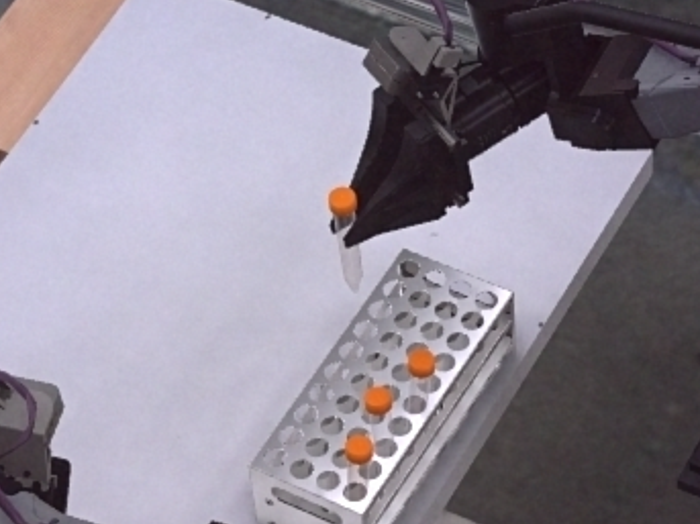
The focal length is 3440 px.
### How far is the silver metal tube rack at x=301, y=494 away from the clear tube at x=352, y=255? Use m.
0.19 m

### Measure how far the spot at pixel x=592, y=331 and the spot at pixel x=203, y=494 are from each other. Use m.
1.00 m

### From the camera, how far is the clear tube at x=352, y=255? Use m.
2.61 m

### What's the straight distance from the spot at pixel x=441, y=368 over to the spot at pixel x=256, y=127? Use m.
0.34 m

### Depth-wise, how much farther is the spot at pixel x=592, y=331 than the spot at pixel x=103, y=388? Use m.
0.85 m

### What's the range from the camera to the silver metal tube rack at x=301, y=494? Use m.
2.63 m

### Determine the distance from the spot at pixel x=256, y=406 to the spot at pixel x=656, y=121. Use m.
0.45 m

